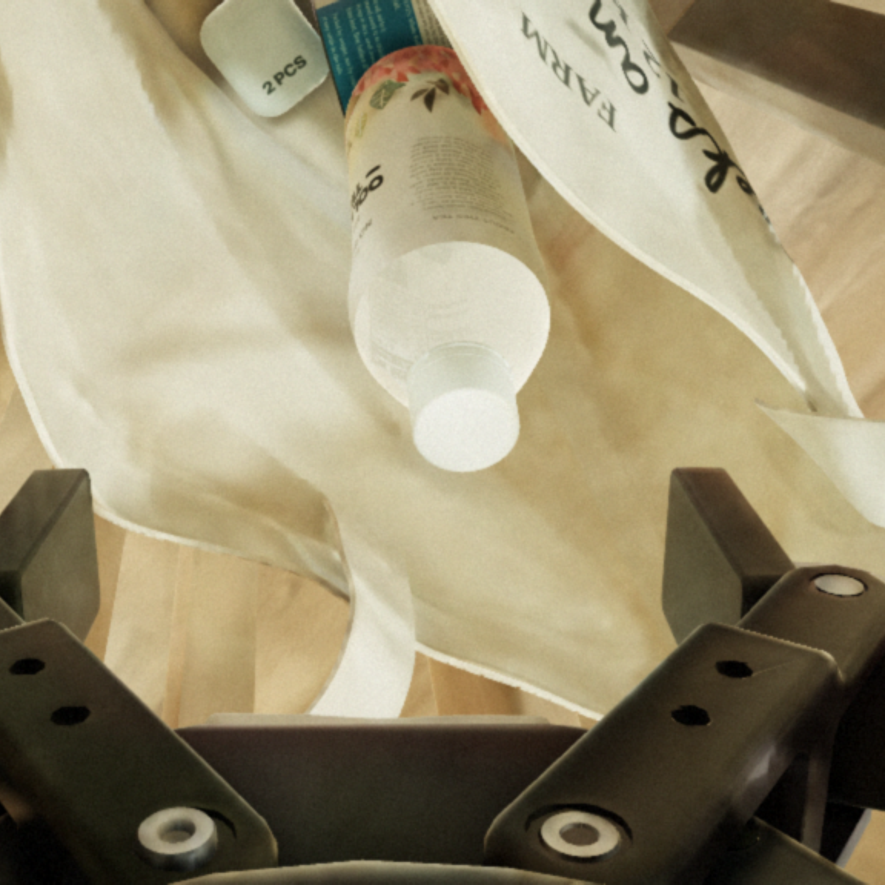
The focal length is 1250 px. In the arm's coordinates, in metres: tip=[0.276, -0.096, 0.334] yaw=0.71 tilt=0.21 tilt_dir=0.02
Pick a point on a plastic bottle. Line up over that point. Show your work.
Plastic bottle: pixel (429, 149)
Spot straight below the gripper: (227, 53)
Offset right in the picture ~ 0.060 m
Offset up in the picture ~ -0.009 m
Picture right, in the arm's axes = (cos(yaw), sin(yaw)) = (cos(0.71), sin(0.71)) = (0.758, 0.652)
Picture up, in the arm's axes = (-sin(yaw), cos(yaw)) = (-0.652, 0.758)
Move = offset right * picture right + offset up * picture up = 0.060 * (0.758, 0.652) + (-0.009) * (-0.652, 0.758) = (0.051, 0.032) m
New position = tip + move = (0.276, -0.096) + (0.051, 0.032) = (0.327, -0.064) m
Length of the move = sqrt(0.051**2 + 0.032**2) = 0.060 m
Lined up before the move (within 0.02 m)? 0.060 >= 0.02, so no
